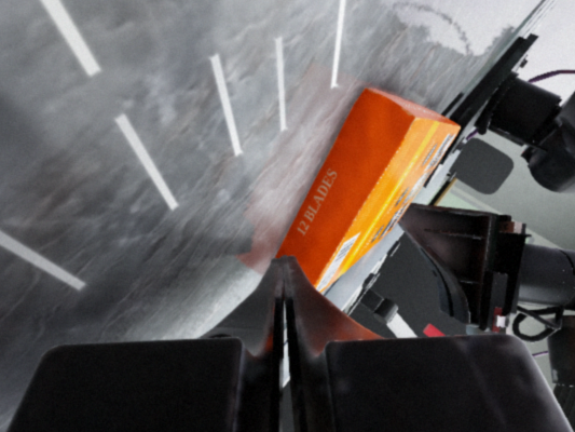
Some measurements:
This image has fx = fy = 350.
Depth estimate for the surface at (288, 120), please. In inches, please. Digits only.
4.0
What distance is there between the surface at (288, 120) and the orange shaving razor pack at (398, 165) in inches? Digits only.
2.6
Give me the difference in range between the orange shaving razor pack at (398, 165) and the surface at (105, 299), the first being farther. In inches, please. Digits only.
2.5
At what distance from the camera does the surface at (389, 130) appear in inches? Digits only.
5.0
